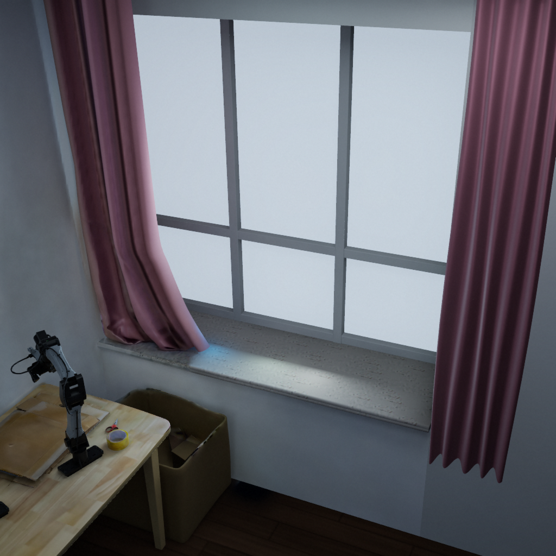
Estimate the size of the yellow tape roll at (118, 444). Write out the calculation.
Physical size ≈ 9.6 cm
Opposite edges: (106, 441), (128, 438)
Size in the image = √((128 - 106)² + (441 - 438)²) = 22 px
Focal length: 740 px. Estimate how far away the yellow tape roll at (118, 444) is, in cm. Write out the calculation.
Depth = focal length · physical size / size in the image = 740 · 9.6 / 22 = 322.9 cm
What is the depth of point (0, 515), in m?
2.948
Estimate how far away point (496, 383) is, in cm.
304.7
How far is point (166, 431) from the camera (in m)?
3.433
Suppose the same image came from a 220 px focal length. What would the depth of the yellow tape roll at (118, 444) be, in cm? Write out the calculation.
Depth = focal length · physical size / size in the image = 220 · 9.6 / 22 = 96.0 cm
